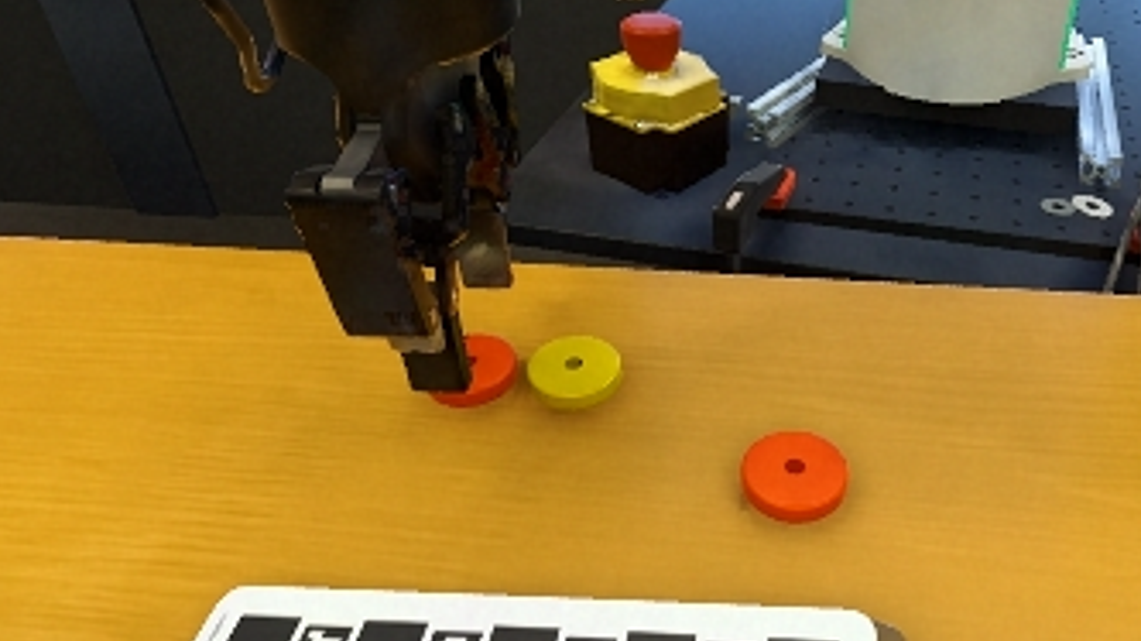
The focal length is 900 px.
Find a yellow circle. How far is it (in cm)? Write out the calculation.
Location: (594, 361)
Edges: (528, 373), (619, 373)
Span in the image = 619 − 528 = 91 px
Actual span ≈ 3.6 cm
Depth = focal length × actual span ÷ span in the image = 900 × 3.6 ÷ 91 = 35.6 cm
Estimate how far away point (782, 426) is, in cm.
35.0
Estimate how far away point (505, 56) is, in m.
0.354
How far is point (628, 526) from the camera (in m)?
0.312
